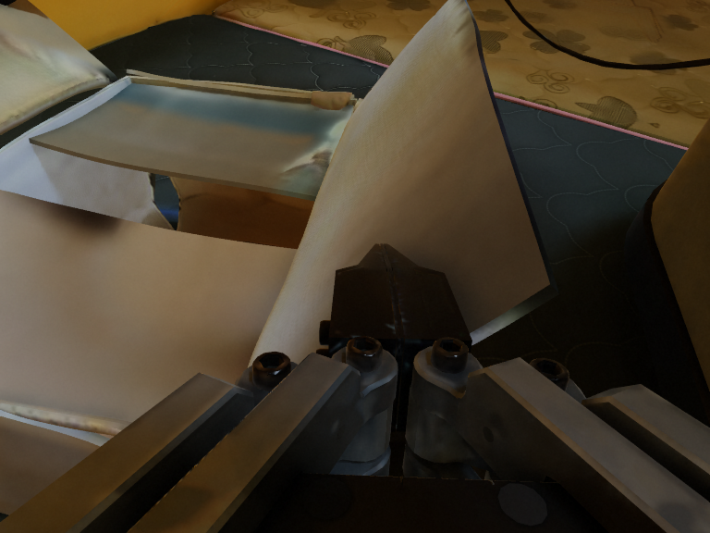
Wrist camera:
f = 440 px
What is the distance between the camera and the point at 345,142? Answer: ~27.4 cm
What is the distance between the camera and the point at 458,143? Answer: ~14.4 cm
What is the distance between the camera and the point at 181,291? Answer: ~23.9 cm
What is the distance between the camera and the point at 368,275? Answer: ~9.4 cm
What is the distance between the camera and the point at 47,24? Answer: ~39.1 cm
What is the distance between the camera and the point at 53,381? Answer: ~19.7 cm
